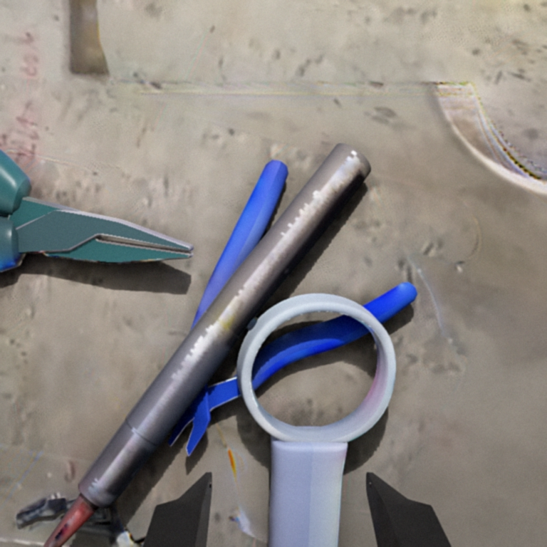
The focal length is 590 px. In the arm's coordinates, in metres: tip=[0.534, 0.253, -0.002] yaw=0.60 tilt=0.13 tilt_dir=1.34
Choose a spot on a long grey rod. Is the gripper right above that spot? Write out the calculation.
Long grey rod: at (273, 258)
Where the gripper would land: (278, 439)
Gap right in the image ≈ -0.002 m
Gap up in the image ≈ 0.072 m
Image right, in the arm's axes = (cos(yaw), sin(yaw)) = (cos(0.60), sin(0.60)) = (0.825, 0.565)
Image up, in the arm's axes = (-sin(yaw), cos(yaw)) = (-0.565, 0.825)
Move = gap right · image right + gap up · image up = -0.002 · (0.825, 0.565) + 0.072 · (-0.565, 0.825) = (-0.042, 0.058) m
Target = tip + move = (0.534, 0.253) + (-0.042, 0.058) = (0.492, 0.311) m
Length of the move = √((-0.042)² + 0.058²) = 0.072 m
Lined up (within 0.02 m)? 0.072 ≥ 0.02, so no
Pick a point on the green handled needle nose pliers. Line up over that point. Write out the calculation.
Green handled needle nose pliers: at (63, 235)
Where the gripper would land: (278, 439)
Gap right in the image ≈ -0.083 m
Gap up in the image ≈ 0.080 m
Image right, in the arm's axes = (cos(yaw), sin(yaw)) = (cos(0.60), sin(0.60)) = (0.825, 0.565)
Image up, in the arm's axes = (-sin(yaw), cos(yaw)) = (-0.565, 0.825)
Move = gap right · image right + gap up · image up = -0.083 · (0.825, 0.565) + 0.080 · (-0.565, 0.825) = (-0.114, 0.019) m
Target = tip + move = (0.534, 0.253) + (-0.114, 0.019) = (0.420, 0.272) m
Length of the move = √((-0.114)² + 0.019²) = 0.116 m
Lined up before moving (within 0.02 m)? 0.116 ≥ 0.02, so no
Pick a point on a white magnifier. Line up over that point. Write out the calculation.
White magnifier: at (290, 377)
Where the gripper would land: (278, 439)
Gap right in the image ≈ 0.005 m
Gap up in the image ≈ 0.025 m
Image right, in the arm's axes = (cos(yaw), sin(yaw)) = (cos(0.60), sin(0.60)) = (0.825, 0.565)
Image up, in the arm's axes = (-sin(yaw), cos(yaw)) = (-0.565, 0.825)
Move = gap right · image right + gap up · image up = 0.005 · (0.825, 0.565) + 0.025 · (-0.565, 0.825) = (-0.010, 0.023) m
Target = tip + move = (0.534, 0.253) + (-0.010, 0.023) = (0.524, 0.276) m
Length of the move = √((-0.010)² + 0.023²) = 0.025 m
Lined up before moving (within 0.02 m)? 0.025 ≥ 0.02, so no
